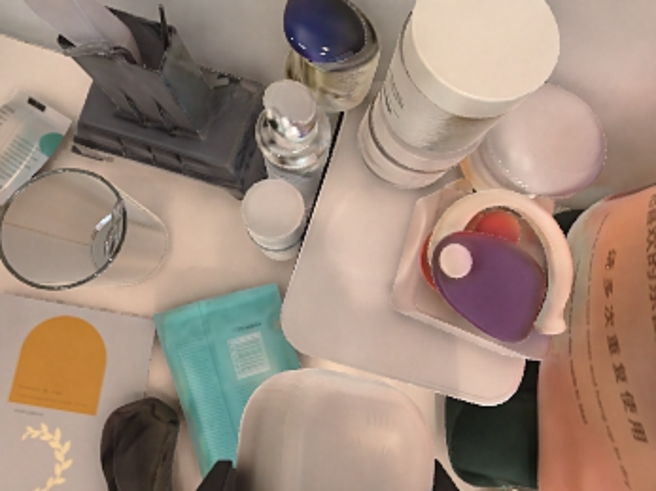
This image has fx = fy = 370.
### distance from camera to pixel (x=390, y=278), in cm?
Close to 23.1 cm.

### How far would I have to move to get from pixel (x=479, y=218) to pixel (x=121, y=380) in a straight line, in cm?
Looks like 30.1 cm.

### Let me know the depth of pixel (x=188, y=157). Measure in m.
It's roughly 0.284 m from the lens.

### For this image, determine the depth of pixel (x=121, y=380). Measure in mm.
That's 308 mm.

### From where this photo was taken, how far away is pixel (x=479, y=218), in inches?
Close to 8.3 in.

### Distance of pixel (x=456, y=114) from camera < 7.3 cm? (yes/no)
no

